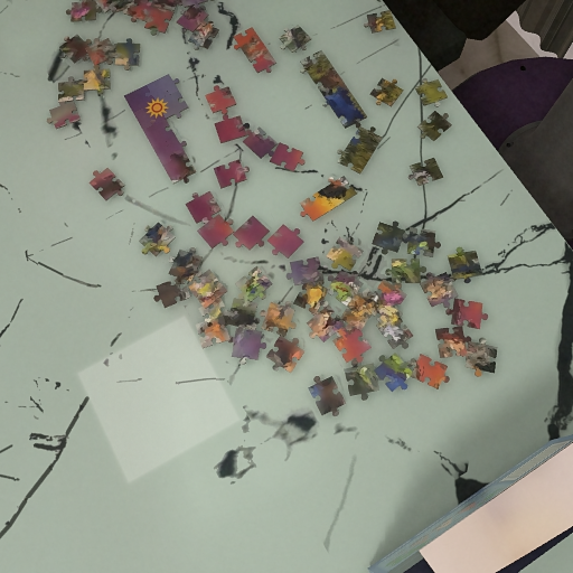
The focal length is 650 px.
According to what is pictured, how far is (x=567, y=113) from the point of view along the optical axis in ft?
3.297

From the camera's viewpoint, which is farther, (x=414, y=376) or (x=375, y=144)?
(x=375, y=144)

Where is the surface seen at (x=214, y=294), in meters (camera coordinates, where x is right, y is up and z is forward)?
(-0.081, -0.009, 0.726)

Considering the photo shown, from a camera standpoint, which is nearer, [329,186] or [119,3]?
[329,186]

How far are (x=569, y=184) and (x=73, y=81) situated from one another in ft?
2.646

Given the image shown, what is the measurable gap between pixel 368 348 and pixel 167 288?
23.5 centimetres

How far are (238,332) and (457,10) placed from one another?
2.497 ft

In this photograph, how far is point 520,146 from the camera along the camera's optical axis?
48.21 inches

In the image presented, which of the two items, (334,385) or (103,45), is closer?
(334,385)

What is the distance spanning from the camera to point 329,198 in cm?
75.7

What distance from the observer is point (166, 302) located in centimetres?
72.5

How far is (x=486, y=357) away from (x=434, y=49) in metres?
0.663

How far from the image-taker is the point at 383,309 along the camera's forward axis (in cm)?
71.2

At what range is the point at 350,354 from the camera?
702 millimetres

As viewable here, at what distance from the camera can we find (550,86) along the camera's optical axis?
51.73 inches

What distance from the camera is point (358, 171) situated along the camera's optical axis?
766 mm

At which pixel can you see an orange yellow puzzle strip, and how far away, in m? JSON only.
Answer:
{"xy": [339, 190], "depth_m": 0.759}

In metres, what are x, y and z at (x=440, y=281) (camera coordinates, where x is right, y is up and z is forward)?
(0.172, 0.006, 0.723)
